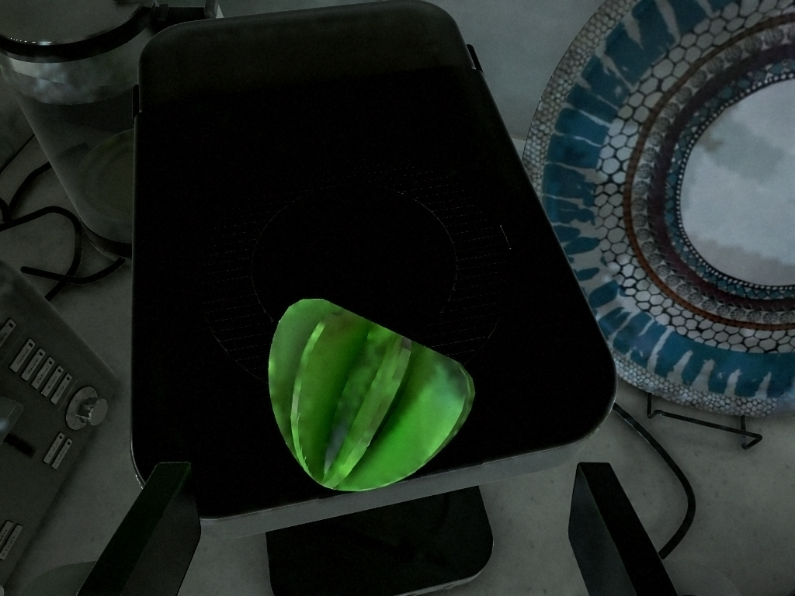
Operator: The toaster seen at <47, 434>: left or right of the hand?
Robot: left
Operator: Point <327, 62>: left or right of the hand?
Robot: left
Operator: Point <259, 177>: left or right of the hand?
Robot: left
Operator: Can you tell me the distance from the gripper's fingers to point <383, 60> (metres)? No need to be exact. Just the number.
Robot: 0.23
Operator: fingertips to the toaster seen at <47, 434>, forward component along the approach axis only (metres)? No need to be exact. Just the number.
Robot: 0.28
Operator: How far does the hand have to reach forward to get level with point <259, 177> (metres)? No need to be exact. Just the number.
Robot: 0.14
